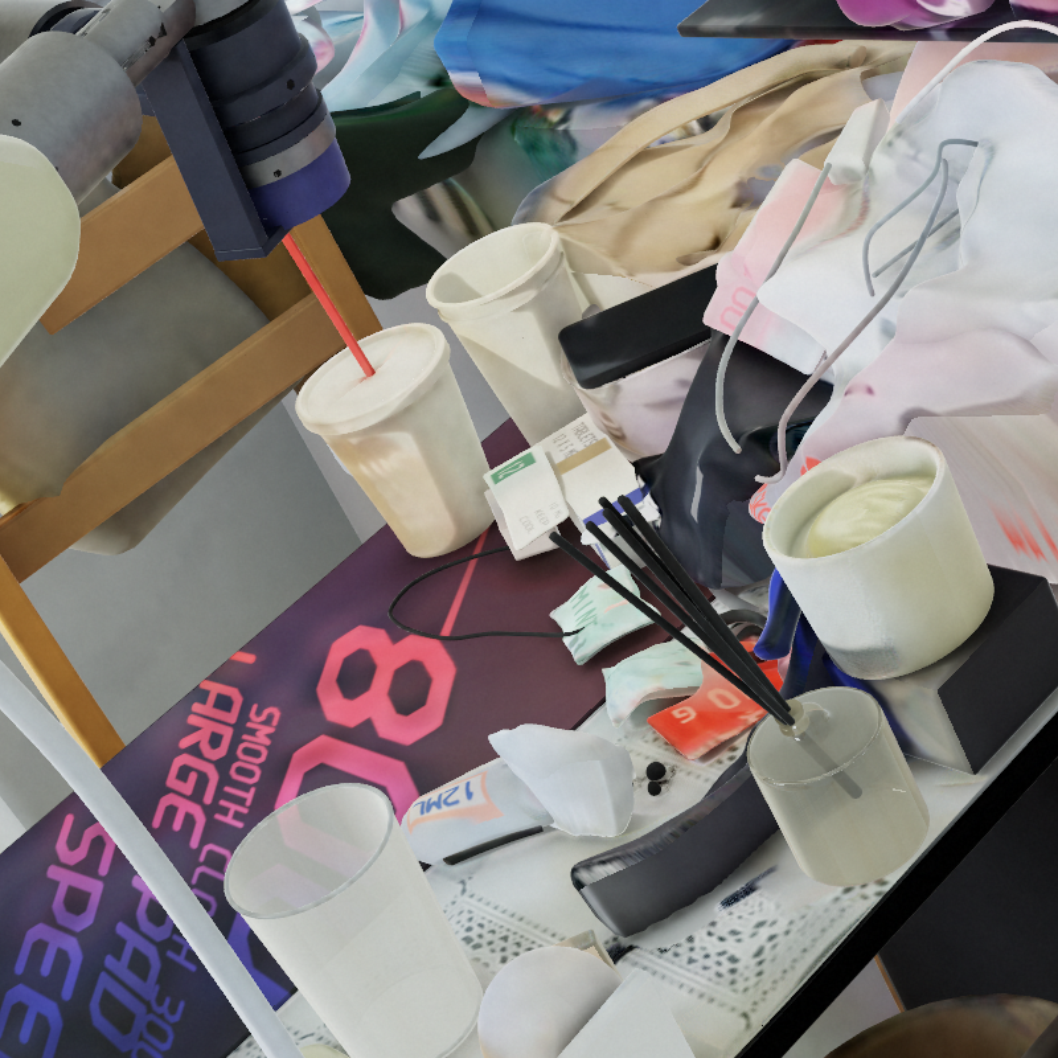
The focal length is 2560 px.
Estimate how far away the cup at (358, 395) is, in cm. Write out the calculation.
Physical size ~ 9.7 cm
Edges: (297, 416), (449, 366)
Apparent size = sqrt((449 - 297)**2 + (416 - 366)**2) = 160 px
Distance = focal length * physical size / apparent size = 2560 * 9.7 / 160 = 155.2 cm
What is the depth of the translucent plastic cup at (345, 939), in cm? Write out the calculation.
Physical size ~ 7.7 cm
Edges: (283, 970), (434, 896)
Apparent size = sqrt((434 - 283)**2 + (970 - 896)**2) = 168 px
Distance = focal length * physical size / apparent size = 2560 * 7.7 / 168 = 117.3 cm
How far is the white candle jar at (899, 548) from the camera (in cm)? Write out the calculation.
Physical size ~ 8.7 cm
Edges: (801, 608), (965, 509)
Apparent size = sqrt((965 - 801)**2 + (608 - 509)**2) = 192 px
Distance = focal length * physical size / apparent size = 2560 * 8.7 / 192 = 116.0 cm
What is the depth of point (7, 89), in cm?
116.9
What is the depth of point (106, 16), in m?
1.244
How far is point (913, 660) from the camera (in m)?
1.168
